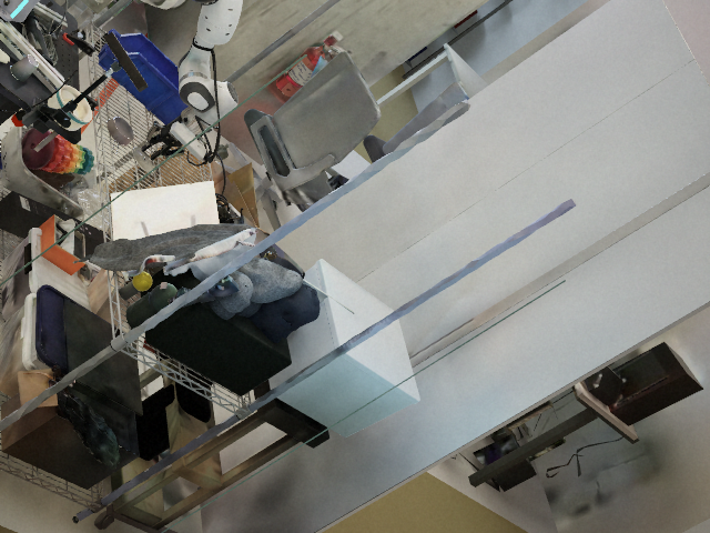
> Pick the farther one: the office chair located at column 336, row 116 or the grey cloth located at column 123, row 250.
[A] the grey cloth
[B] the office chair
[B]
> Checking: how far is the navy lid located at column 50, row 320 from my camera right now?
[A] 743 centimeters
[B] 1376 centimeters
[C] 401 centimeters
[C]
> Depth reading at the point at column 168, row 128?
[A] 254 centimeters
[B] 157 centimeters
[C] 97 centimeters
[D] 410 centimeters
[D]
> What is the distance between the office chair located at column 336, row 116 and the grey cloth located at column 123, row 250, measured point to point?
[A] 223 centimeters
[B] 315 centimeters
[C] 446 centimeters
[D] 158 centimeters
[A]
> Depth of the point at column 13, row 330 from the viewer?
[A] 231 centimeters
[B] 705 centimeters
[C] 133 centimeters
[D] 404 centimeters
[D]
> From where this photo was taken, how far away is the point at column 63, row 443?
[A] 1014 centimeters
[B] 626 centimeters
[C] 1643 centimeters
[D] 386 centimeters
[D]
> Which is the far one, the point at column 262, row 343 or the point at column 172, row 111?
[A] the point at column 262, row 343
[B] the point at column 172, row 111
[B]
> Is it more than 200 centimeters from the camera to the point at column 22, row 279?
[A] No
[B] Yes
[B]
